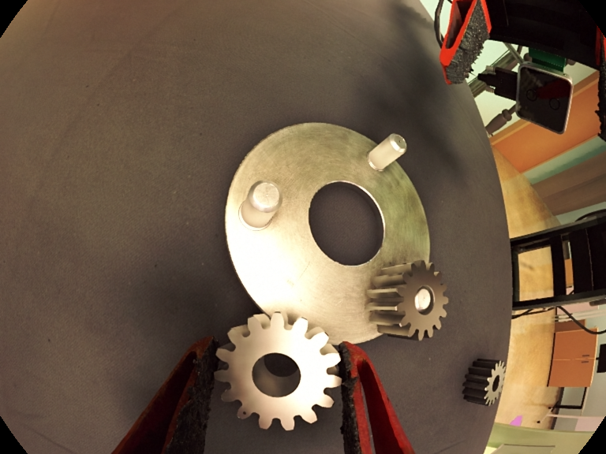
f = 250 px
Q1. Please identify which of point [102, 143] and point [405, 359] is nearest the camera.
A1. Point [102, 143].

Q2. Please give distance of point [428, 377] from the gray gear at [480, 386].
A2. 5.7 centimeters.

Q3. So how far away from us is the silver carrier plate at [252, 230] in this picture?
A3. 11.7 centimeters.

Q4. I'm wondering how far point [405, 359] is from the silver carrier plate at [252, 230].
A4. 12.9 centimeters.

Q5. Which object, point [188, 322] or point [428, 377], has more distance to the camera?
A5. Point [428, 377].

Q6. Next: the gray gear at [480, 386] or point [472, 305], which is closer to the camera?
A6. The gray gear at [480, 386].

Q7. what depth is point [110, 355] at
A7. 8.2 centimeters.

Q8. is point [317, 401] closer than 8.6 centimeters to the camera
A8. Yep.

